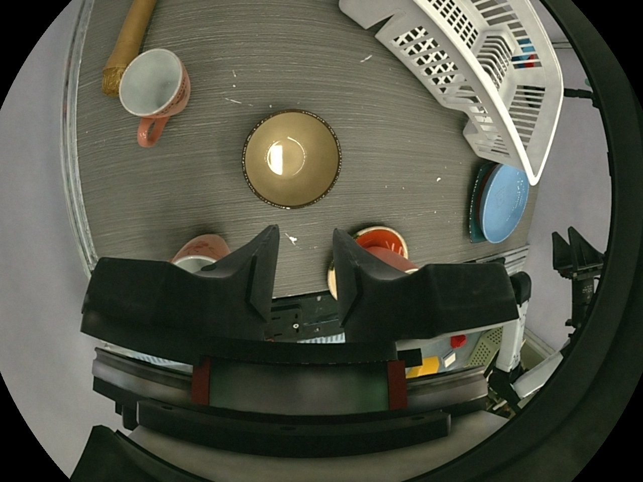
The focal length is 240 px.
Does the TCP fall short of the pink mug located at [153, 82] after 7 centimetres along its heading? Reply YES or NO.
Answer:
YES
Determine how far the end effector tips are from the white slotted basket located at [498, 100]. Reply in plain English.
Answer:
The white slotted basket located at [498, 100] lies roughly 27.5 centimetres from the fingertips.
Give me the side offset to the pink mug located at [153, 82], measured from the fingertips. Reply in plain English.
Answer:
For the fingers to line up with the pink mug located at [153, 82], the hand should shift 18.3 centimetres to the left.
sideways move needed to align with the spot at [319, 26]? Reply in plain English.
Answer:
Measured sideways from the fingers, the position of the spot at [319, 26] is 0.9 centimetres to the right.
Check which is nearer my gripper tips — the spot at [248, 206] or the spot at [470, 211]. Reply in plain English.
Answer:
Measured against the spot at [248, 206] and the spot at [470, 211], the gripper tips sit closer to the spot at [248, 206].
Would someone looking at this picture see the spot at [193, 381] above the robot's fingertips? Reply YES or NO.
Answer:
NO.
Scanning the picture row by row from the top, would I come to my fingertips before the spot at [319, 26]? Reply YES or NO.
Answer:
NO.
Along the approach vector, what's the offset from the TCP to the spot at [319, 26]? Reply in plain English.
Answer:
The along-axis distance from the fingertips to the spot at [319, 26] works out to 29.1 centimetres.
